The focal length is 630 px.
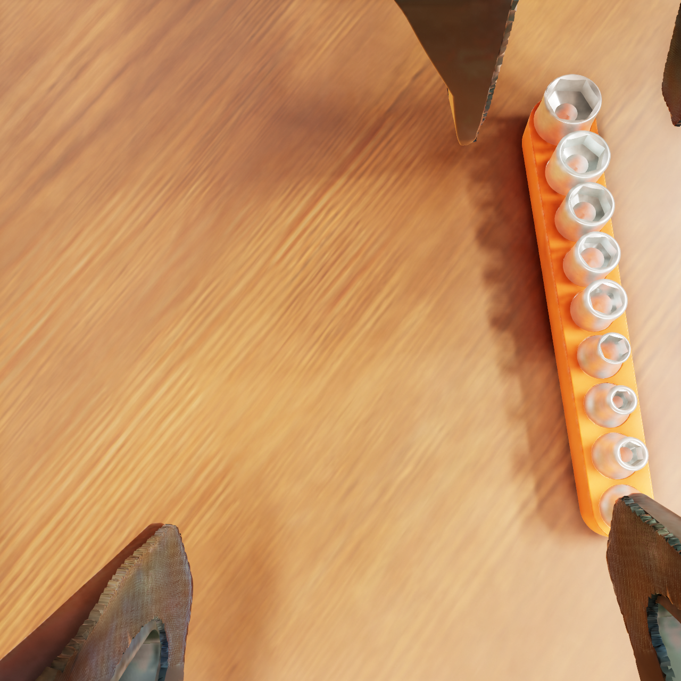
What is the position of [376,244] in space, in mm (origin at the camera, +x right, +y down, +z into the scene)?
(11, -29, 187)

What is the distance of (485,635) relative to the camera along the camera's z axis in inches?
6.35

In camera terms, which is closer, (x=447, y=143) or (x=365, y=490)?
(x=365, y=490)

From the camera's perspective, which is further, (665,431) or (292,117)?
(292,117)

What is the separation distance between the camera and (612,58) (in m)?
0.20

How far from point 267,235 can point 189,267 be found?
0.03 meters

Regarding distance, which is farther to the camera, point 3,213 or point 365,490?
point 3,213

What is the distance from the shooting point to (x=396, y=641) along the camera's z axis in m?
0.16

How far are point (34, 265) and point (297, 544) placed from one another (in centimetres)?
11.6

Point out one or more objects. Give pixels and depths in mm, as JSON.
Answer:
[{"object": "metal socket", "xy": [557, 110], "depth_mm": 178}]

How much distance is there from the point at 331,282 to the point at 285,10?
9.6 centimetres

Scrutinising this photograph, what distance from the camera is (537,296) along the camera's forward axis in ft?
0.59

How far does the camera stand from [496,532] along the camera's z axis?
6.55 inches

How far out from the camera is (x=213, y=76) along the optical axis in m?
0.20

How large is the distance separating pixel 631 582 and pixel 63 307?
16.6 centimetres

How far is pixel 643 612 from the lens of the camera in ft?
0.28

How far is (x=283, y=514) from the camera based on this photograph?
17.1 cm

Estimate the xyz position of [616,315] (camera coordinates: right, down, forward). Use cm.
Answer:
(6.8, -0.6, 15.4)
